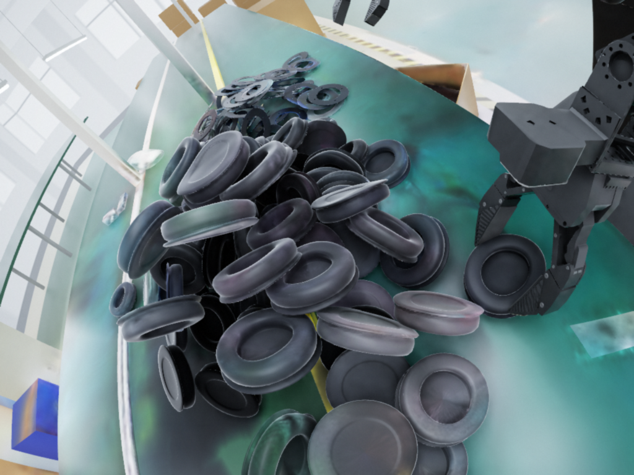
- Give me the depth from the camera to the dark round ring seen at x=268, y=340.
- 290 mm.
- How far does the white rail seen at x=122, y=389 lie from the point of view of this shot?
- 541 mm.
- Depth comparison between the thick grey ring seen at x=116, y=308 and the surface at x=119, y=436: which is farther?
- The thick grey ring seen at x=116, y=308.
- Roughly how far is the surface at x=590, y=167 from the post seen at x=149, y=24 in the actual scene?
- 1088 mm.
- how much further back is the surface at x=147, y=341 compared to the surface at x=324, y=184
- 140 mm.
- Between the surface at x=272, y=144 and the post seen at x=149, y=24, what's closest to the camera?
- The surface at x=272, y=144.
